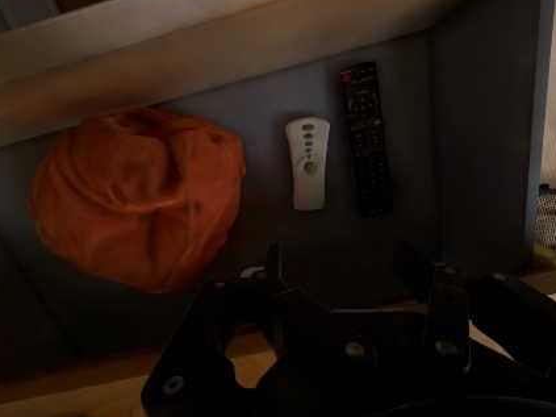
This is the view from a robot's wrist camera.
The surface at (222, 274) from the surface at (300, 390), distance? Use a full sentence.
distance from the surface at (222, 274) to the surface at (300, 390) is roughly 40.5 cm
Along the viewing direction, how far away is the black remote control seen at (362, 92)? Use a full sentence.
From the lens, the black remote control seen at (362, 92) is about 34.7 cm away.
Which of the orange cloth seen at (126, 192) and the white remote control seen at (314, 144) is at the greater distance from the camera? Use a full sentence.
Between the orange cloth seen at (126, 192) and the white remote control seen at (314, 144), the more distant from the lens is the white remote control.
